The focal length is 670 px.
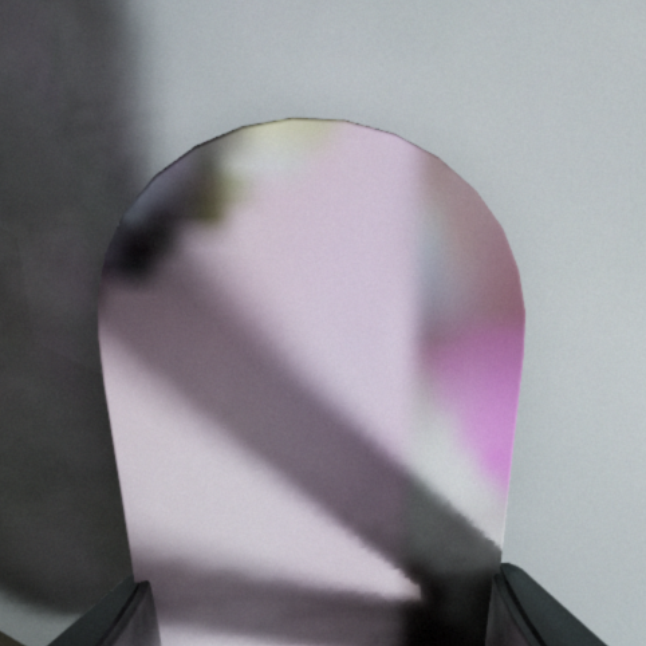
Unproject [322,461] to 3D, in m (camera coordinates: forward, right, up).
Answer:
(0.081, 0.000, -0.017)

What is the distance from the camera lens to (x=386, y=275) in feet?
0.238

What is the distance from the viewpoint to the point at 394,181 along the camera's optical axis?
69 mm

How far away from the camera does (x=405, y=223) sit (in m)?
0.070

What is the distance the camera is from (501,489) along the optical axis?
3.27 inches

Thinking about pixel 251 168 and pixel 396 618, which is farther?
pixel 396 618

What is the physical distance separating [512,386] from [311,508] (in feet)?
0.095

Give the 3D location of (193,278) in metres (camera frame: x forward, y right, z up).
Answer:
(0.073, -0.014, 0.005)

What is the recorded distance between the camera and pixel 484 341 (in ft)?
0.248

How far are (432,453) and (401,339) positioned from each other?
0.62 inches

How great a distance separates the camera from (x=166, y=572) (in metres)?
0.088

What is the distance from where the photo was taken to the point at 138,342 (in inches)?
2.99

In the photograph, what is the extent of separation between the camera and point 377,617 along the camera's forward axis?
91 mm

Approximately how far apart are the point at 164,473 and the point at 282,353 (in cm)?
2.2

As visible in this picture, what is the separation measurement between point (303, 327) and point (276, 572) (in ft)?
0.115

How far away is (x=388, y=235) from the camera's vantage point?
7.1 cm

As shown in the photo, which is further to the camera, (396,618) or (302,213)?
(396,618)

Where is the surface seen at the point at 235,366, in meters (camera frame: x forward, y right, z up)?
(0.077, -0.010, -0.005)
